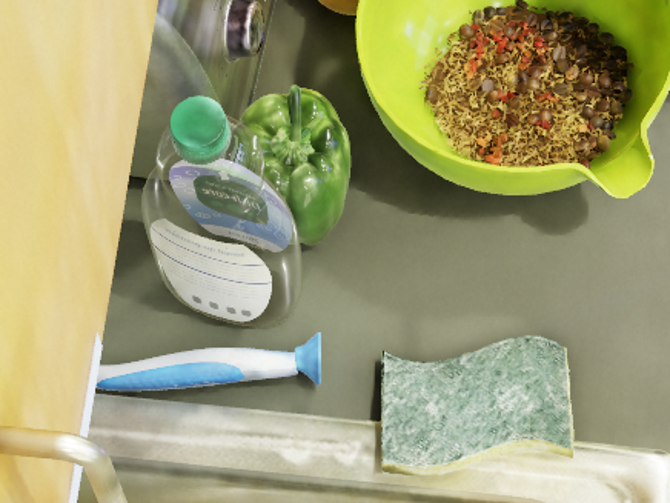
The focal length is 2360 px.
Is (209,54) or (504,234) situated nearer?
(209,54)

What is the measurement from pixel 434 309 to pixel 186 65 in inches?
8.68

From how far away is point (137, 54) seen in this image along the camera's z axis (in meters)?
0.909

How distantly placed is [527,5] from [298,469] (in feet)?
1.064

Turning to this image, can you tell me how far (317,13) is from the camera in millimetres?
1478

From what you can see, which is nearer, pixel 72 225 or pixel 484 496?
pixel 72 225

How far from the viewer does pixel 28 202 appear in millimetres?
735

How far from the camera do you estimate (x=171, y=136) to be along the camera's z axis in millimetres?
1202

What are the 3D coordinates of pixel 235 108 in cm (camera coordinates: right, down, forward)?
(-5.9, -8.4, 139.4)

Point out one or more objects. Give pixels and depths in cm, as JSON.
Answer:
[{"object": "dry food", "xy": [555, 94], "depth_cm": 142.8}, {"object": "green bowl", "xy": [391, 14], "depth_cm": 142.5}, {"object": "clear bottle", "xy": [254, 254], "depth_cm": 128.4}]

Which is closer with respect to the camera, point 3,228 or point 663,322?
point 3,228

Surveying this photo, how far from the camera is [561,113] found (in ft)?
4.677

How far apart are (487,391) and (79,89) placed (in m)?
0.599

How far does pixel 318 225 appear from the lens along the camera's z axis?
1360 mm

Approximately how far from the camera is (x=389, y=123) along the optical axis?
1351mm

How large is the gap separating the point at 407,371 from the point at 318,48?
22.6 centimetres

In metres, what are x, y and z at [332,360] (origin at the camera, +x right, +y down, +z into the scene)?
(-0.001, 0.064, 1.385)

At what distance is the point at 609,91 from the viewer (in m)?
1.419
